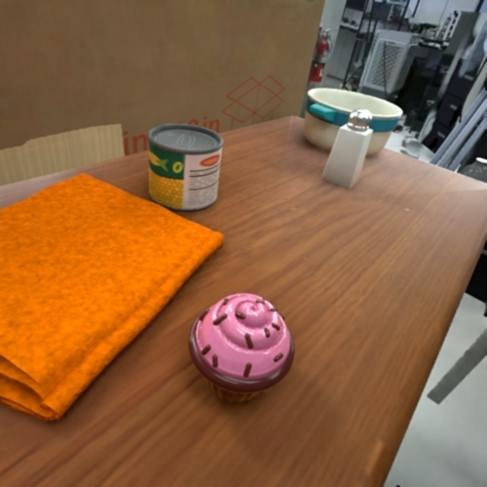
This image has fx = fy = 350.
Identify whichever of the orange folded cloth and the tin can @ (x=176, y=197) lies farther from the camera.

The tin can.

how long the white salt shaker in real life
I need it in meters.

0.082 m.

